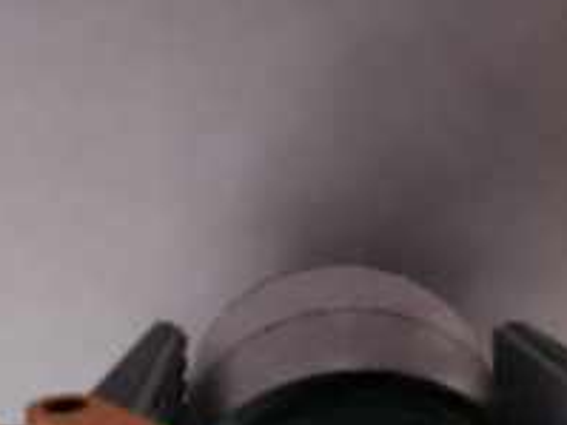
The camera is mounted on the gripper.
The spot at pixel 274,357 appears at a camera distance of 147 mm.
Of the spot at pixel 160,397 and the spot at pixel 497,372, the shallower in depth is the spot at pixel 160,397.
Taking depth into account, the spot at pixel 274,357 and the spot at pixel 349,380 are 15 mm apart.
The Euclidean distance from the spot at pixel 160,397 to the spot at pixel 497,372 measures 79 mm.
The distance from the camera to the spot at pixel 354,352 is 143 mm.
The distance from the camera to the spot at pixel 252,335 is 159 mm.
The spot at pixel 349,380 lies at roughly 140 mm from the camera.
